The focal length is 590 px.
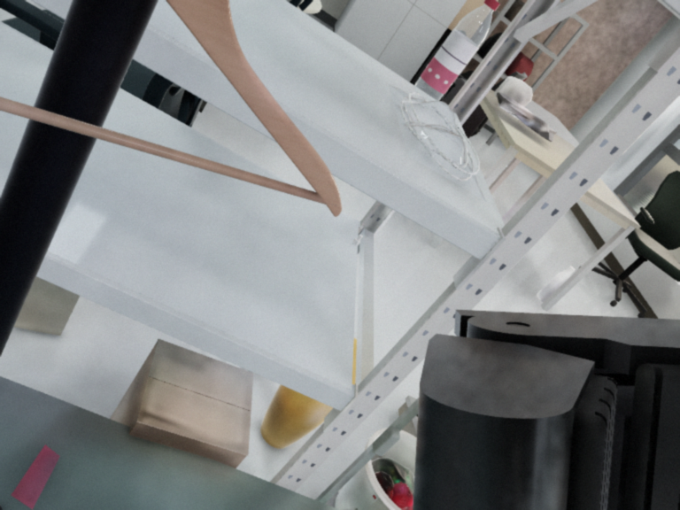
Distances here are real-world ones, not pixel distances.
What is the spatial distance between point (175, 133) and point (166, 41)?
2.190ft

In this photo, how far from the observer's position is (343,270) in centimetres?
141.2

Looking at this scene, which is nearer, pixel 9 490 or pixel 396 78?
pixel 9 490

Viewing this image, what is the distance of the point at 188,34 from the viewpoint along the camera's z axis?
2.691 feet

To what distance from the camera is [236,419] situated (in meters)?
1.303

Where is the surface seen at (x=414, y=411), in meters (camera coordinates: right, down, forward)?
(0.157, 0.329, 1.237)

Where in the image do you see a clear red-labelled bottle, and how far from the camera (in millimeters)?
(475,26), 1258 millimeters

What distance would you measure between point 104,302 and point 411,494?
3.169 ft

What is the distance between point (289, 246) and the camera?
4.451ft

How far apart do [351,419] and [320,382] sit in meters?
0.123

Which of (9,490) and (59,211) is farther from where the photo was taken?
(9,490)

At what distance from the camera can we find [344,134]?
0.883 m

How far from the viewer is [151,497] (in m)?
1.116

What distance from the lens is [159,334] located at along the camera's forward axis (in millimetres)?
1795

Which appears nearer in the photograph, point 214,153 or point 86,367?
point 214,153

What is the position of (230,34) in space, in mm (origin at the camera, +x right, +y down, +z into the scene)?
(-68, -137, 365)

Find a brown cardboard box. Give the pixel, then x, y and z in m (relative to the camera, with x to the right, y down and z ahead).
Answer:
(207,404), at (-0.290, 0.327, 1.289)

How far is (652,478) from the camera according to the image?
6.5 centimetres

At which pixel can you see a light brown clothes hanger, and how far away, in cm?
(220, 28), 36.0 cm

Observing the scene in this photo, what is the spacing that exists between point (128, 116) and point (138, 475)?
2.573ft

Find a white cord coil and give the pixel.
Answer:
[441,140]
